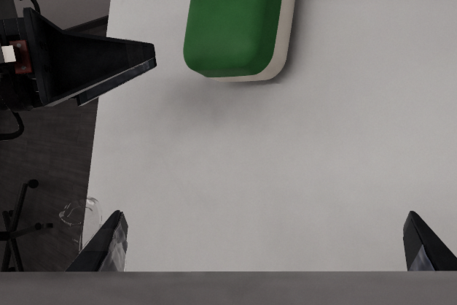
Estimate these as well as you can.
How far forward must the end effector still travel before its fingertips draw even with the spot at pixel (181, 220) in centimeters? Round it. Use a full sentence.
Measured along the approach axis, the fingertips are short of the spot at pixel (181, 220) by 19 cm.
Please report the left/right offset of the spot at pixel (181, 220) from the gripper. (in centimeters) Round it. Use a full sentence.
Measured sideways from the fingers, the position of the spot at pixel (181, 220) is 8 cm left.
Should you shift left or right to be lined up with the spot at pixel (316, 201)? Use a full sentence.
For alignment with the spot at pixel (316, 201), the direction of travel is right.
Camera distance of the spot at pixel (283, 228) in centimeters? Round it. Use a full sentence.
From the viewpoint of this photo, the spot at pixel (283, 228) is 35 cm away.
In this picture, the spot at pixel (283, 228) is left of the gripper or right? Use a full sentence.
Relative to my fingers, the spot at pixel (283, 228) is on my right.
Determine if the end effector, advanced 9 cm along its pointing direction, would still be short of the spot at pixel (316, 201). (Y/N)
Y
